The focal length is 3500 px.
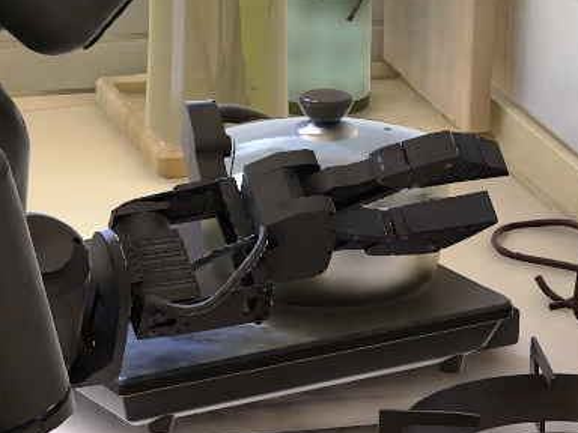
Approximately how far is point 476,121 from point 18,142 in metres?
1.57

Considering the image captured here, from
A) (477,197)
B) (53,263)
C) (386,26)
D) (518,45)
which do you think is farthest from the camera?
(386,26)

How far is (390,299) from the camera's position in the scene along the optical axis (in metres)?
2.70

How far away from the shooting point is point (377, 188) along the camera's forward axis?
7.944 feet

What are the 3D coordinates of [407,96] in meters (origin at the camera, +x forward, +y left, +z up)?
(3.447, -0.116, 0.118)

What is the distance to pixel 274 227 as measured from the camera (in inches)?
94.17

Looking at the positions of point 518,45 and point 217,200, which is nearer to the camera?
point 217,200

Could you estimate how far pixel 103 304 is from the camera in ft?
7.94

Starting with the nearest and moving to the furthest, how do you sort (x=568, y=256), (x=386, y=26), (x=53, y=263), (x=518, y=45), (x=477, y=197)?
(x=53, y=263) < (x=477, y=197) < (x=568, y=256) < (x=518, y=45) < (x=386, y=26)

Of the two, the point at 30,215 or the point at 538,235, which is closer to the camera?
the point at 30,215

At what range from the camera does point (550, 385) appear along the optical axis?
2499 millimetres

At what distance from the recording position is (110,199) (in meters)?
3.14

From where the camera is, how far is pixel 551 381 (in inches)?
98.24

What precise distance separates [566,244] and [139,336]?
2.411ft

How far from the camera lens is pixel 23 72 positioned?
3452mm

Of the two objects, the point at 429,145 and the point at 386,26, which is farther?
the point at 386,26

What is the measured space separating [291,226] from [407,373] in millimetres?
362

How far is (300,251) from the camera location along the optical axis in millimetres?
2424

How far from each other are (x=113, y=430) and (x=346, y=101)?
321 millimetres

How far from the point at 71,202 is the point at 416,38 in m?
0.45

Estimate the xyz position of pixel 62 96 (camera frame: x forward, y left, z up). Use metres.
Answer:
(3.457, 0.224, 0.118)

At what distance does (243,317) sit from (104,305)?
0.314 feet

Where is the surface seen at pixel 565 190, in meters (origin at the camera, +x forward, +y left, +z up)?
(3.111, -0.245, 0.023)
